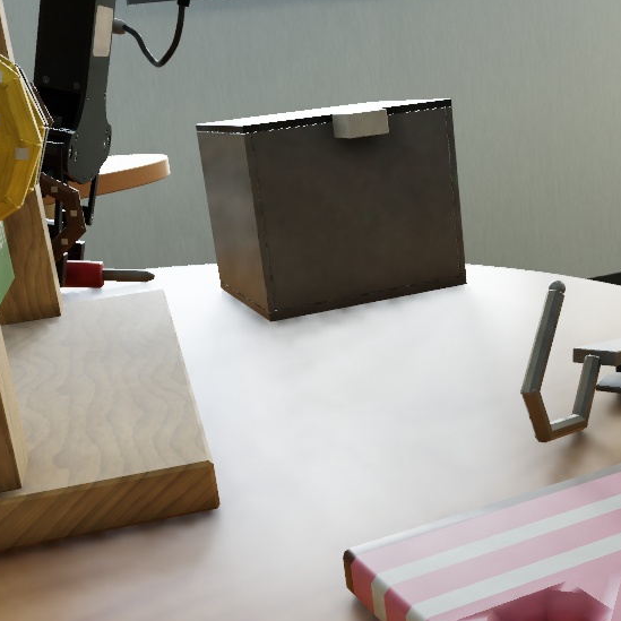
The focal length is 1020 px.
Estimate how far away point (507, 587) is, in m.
0.165
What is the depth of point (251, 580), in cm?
19.8
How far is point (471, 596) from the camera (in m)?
0.164
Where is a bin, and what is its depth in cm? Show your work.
Location: (377, 177)
Endpoints: (323, 108), (348, 307)
Apparent span = √((348 − 323)² + (307 − 108)²) = 201 px
Actual span ≈ 7.9 cm
Distance = focal length × actual span ÷ apparent span = 1020 × 7.9 ÷ 201 = 40.1 cm
